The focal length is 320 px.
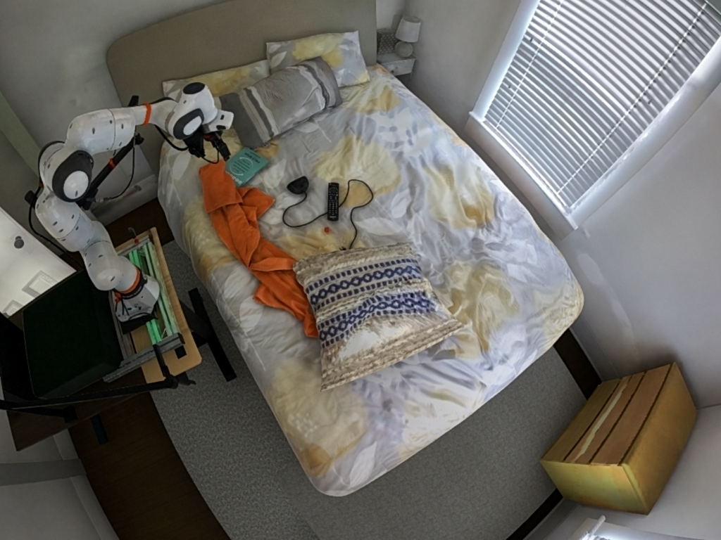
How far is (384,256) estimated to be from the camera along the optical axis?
121.5 centimetres

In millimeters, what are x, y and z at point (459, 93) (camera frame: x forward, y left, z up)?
(2012, -714, 1278)

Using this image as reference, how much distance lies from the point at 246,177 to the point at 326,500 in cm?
173.9

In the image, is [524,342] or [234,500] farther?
[234,500]

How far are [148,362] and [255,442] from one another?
2.757 ft

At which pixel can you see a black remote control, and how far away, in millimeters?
(332, 197), 1440 millimeters

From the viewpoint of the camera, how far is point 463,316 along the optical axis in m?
1.265

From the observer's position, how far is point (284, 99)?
4.868ft

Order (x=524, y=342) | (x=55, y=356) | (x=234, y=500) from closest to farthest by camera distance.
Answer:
(x=55, y=356) → (x=524, y=342) → (x=234, y=500)

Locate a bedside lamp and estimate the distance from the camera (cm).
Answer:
[406, 35], 189.0 cm

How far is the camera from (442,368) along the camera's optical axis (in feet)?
3.850

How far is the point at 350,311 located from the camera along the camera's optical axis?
3.572 ft

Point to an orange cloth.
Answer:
[284, 290]

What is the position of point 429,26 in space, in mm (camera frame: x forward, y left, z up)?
(1837, -503, 1771)

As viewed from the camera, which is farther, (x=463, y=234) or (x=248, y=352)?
(x=463, y=234)

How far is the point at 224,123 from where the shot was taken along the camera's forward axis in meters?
0.897

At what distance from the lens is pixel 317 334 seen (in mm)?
1162

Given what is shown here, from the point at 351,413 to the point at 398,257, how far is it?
604 millimetres

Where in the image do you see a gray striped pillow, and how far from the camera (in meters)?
[305, 79], 1.497 meters

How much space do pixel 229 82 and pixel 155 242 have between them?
949mm

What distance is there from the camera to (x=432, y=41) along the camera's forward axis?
1.913 m
